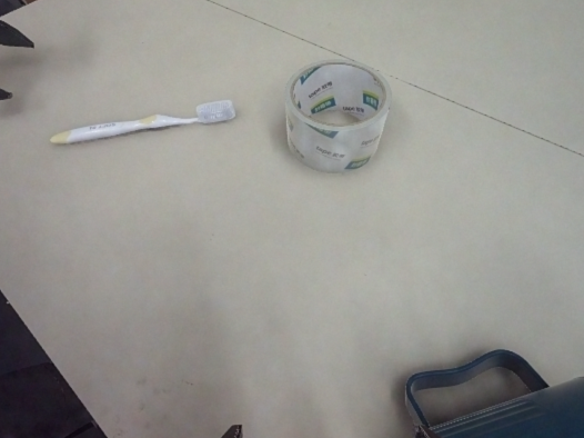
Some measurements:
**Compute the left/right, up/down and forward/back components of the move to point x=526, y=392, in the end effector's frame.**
133mm to the right, then 58mm down, then 73mm forward

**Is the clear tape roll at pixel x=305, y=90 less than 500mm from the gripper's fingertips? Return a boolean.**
True

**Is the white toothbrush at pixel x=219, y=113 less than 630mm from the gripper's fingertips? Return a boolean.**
True

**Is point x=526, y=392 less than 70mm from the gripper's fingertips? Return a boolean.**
False

